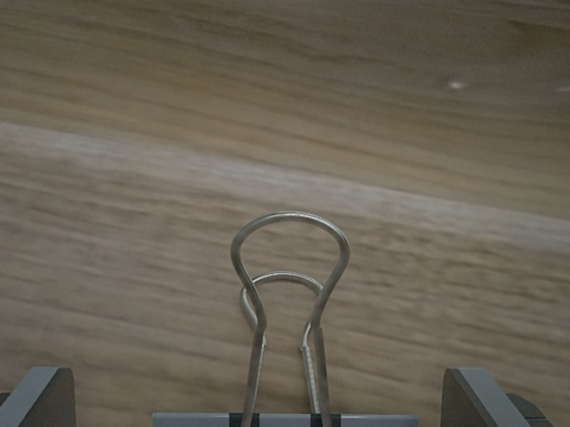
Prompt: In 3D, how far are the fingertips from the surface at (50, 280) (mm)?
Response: 75 mm.

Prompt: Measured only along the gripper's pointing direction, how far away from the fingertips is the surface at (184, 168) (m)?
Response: 0.078 m.

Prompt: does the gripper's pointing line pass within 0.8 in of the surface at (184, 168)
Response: No.

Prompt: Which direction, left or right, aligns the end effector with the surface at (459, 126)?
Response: Right.

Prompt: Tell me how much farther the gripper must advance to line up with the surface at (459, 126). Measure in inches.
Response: 3.5 in.

